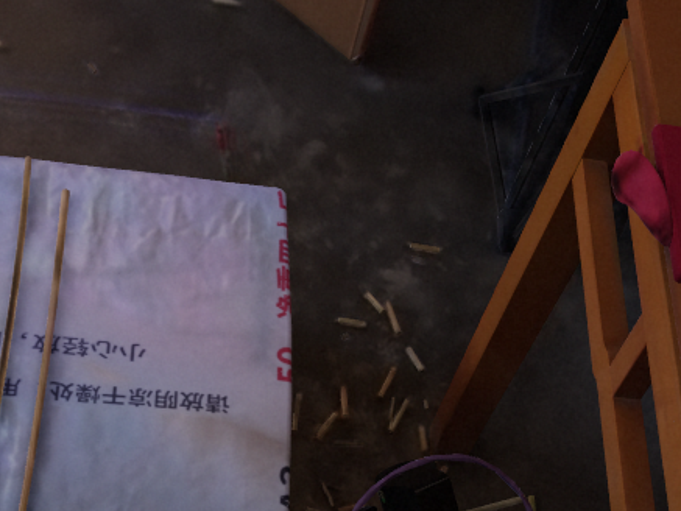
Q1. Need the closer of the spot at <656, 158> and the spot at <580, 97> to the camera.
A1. spot at <656, 158>

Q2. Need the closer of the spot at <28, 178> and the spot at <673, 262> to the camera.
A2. spot at <673, 262>

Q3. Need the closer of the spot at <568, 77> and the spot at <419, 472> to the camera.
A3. spot at <419, 472>

